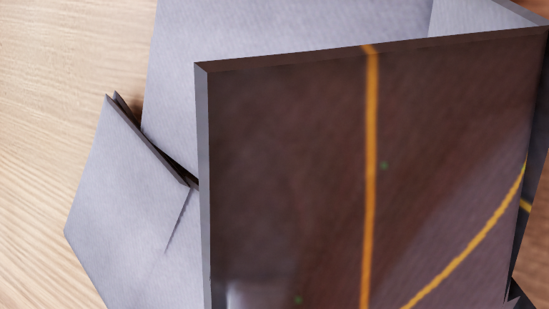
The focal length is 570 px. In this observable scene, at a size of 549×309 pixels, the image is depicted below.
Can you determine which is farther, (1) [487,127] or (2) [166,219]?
(2) [166,219]

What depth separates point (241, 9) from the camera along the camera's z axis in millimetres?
246

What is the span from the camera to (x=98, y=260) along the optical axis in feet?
1.17

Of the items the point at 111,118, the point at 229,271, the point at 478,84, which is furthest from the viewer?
the point at 111,118

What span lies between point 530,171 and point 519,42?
0.03 m

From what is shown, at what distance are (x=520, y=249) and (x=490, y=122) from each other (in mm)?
91

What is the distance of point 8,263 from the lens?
492 mm

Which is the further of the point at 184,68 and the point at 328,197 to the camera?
the point at 184,68

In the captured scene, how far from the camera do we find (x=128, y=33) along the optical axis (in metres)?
0.33

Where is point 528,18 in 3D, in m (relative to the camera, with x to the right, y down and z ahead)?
(0.056, -0.030, 0.125)

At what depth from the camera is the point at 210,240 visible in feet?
0.27

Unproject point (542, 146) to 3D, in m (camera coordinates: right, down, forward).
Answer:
(0.057, -0.002, 0.121)

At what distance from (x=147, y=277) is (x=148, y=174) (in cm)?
6.1

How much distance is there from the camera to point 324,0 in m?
0.22

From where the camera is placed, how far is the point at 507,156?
120 millimetres

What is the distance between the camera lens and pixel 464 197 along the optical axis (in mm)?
117

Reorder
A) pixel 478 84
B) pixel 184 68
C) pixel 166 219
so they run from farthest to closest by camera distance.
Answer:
pixel 166 219 → pixel 184 68 → pixel 478 84

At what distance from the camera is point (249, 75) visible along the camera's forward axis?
0.08 metres

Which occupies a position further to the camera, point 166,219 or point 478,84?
point 166,219

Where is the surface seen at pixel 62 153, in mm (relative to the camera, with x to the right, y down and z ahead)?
(-149, -1, 403)

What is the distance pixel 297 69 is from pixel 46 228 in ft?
1.30

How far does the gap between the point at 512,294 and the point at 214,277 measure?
0.330 feet

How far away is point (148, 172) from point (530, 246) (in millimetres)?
192
